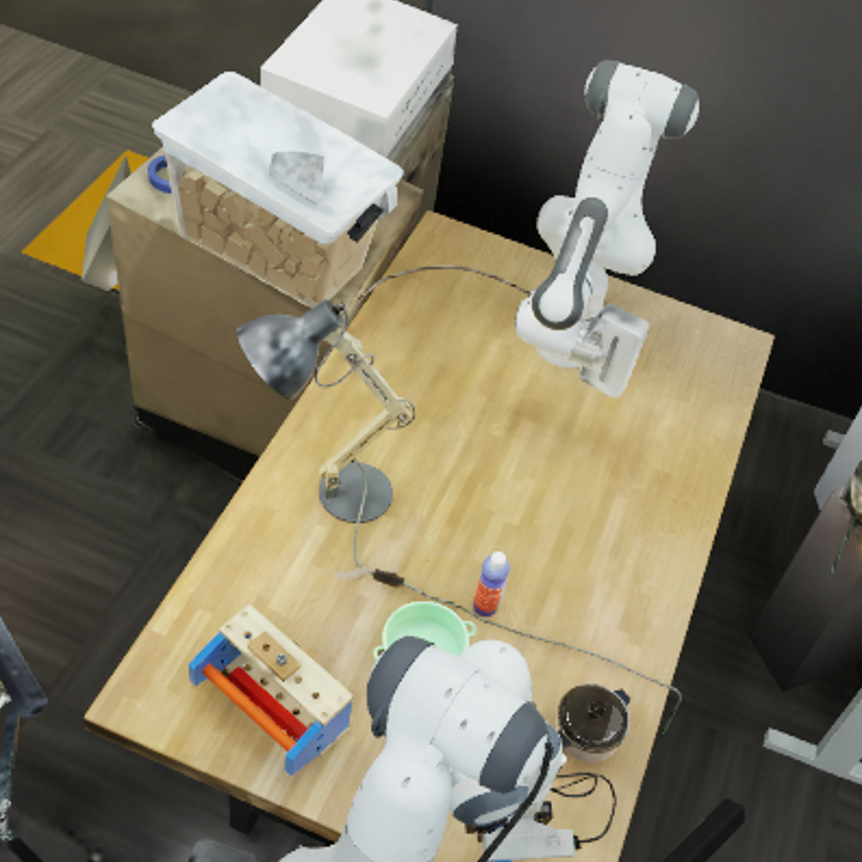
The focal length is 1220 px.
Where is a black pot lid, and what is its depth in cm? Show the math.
Pixel: (598, 706)
Endpoints: (558, 717), (627, 717)
Size in the image = 627 - 558 = 69 px
Physical size ≈ 12.1 cm
Distance = focal length * physical size / size in the image = 1220 * 12.1 / 69 = 213.9 cm
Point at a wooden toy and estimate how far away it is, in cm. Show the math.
Pixel: (307, 685)
Endpoints: (215, 636), (331, 744)
Size in the image = sqrt((331 - 215)^2 + (744 - 636)^2) = 158 px
Physical size ≈ 26.7 cm
Distance = focal length * physical size / size in the image = 1220 * 26.7 / 158 = 206.2 cm
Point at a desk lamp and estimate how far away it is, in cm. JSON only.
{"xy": [274, 341], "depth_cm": 205.0}
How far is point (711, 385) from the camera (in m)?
2.786
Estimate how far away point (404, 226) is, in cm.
297.4
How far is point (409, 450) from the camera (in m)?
2.535
